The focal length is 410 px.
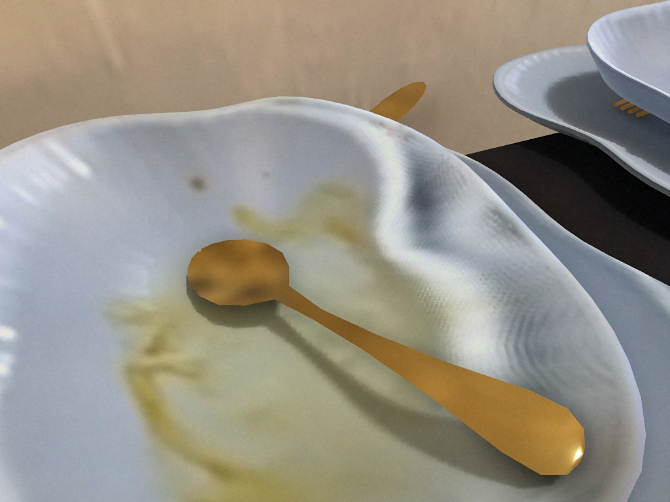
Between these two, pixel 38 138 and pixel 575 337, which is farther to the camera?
pixel 38 138

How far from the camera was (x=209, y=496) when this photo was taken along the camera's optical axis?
0.103m

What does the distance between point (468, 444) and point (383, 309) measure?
5.6cm

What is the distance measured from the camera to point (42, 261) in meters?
0.140

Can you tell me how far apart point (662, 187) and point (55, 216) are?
25.4 centimetres

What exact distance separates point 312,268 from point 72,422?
0.300ft

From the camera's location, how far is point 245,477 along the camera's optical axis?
108 mm

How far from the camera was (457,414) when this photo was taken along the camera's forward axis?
9.8cm

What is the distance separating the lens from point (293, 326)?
0.145m

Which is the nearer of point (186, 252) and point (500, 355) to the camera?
point (500, 355)

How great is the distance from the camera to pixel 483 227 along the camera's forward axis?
14.4 cm

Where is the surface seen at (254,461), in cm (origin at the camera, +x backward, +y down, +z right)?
(-11.3, 5.9, -2.2)

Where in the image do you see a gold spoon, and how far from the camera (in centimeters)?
(532, 416), 9.3 centimeters

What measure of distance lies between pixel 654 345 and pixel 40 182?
0.224 m

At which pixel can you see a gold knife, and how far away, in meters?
(398, 107), 0.242 meters

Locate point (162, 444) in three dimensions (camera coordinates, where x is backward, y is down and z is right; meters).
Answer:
(-0.114, 0.054, -0.048)

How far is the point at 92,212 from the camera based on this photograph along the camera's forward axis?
0.526 feet

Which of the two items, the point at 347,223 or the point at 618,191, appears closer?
the point at 347,223

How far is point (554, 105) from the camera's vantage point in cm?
27.6
